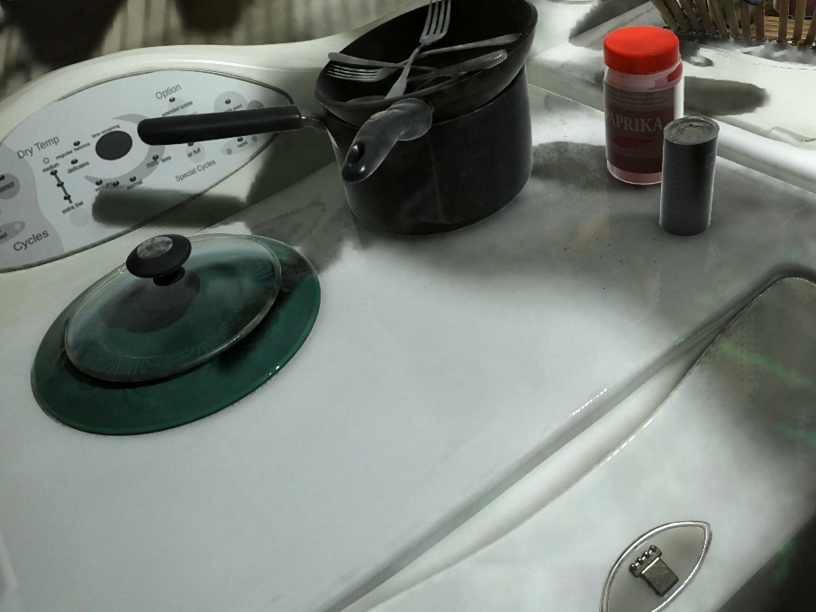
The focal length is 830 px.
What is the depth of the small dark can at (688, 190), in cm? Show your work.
Physical size ≈ 9.7 cm
Edges: (687, 236), (691, 116)
Size in pixels = sqrt((691 - 687)^2 + (236 - 116)^2) = 120 px
Depth = focal length * physical size / size in pixels = 830 * 9.7 / 120 = 67.1 cm
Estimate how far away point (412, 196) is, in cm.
71.4
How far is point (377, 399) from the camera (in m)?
0.597
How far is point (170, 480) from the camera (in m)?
0.566
